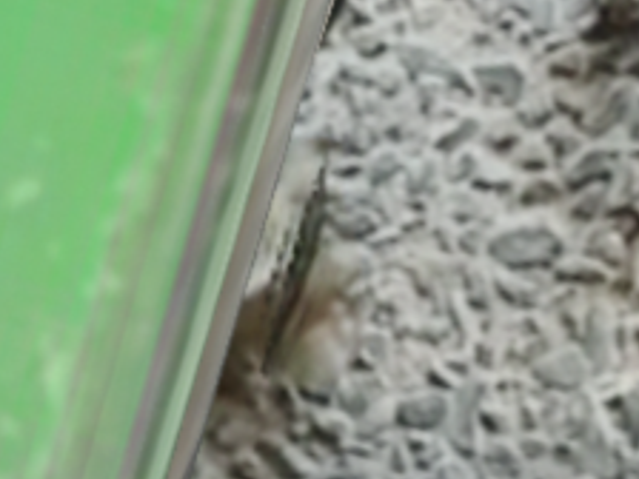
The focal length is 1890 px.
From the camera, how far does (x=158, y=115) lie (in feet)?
0.507

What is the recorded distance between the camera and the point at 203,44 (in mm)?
154

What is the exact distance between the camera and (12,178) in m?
0.155

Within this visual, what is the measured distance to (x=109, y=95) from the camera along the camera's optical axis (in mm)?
155

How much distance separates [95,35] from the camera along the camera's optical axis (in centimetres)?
15.4

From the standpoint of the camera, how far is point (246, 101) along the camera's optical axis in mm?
156

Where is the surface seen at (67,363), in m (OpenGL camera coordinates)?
(-0.021, -0.010, -0.156)

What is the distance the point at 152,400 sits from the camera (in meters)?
0.157

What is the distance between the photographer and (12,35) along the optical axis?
0.155 metres

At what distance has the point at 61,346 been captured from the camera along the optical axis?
0.156m
